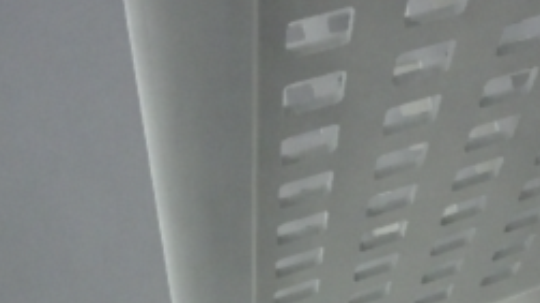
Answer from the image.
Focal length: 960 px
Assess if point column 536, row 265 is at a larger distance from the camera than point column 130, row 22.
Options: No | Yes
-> Yes
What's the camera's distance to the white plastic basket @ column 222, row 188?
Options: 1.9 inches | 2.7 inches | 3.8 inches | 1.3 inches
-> 3.8 inches
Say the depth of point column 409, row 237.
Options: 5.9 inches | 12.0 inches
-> 5.9 inches
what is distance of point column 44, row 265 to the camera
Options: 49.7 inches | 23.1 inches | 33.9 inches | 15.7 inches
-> 23.1 inches
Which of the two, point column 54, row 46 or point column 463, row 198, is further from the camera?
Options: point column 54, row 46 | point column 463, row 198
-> point column 54, row 46
